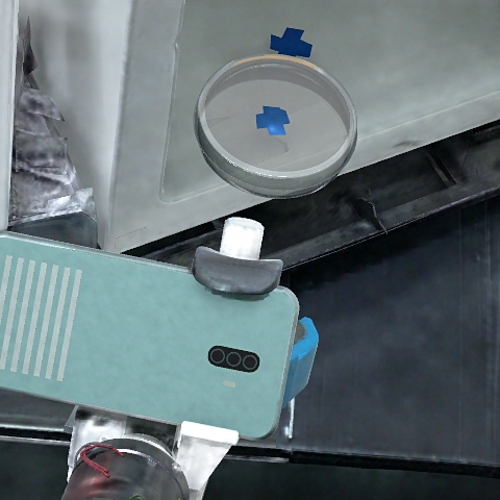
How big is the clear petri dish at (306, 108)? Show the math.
True span ≈ 9.5 cm
Edges: (192, 122), (357, 122)
Span in pixels = 357 - 192 = 165 px
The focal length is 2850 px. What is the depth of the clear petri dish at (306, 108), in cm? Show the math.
Distance = focal length * true span / span in pixels = 2850 * 9.5 / 165 = 164.1 cm
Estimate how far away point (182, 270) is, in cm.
133.2
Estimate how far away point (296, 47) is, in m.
1.700
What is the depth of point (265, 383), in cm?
133.6
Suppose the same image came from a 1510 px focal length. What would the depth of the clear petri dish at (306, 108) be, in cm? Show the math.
Distance = focal length * true span / span in pixels = 1510 * 9.5 / 165 = 86.9 cm
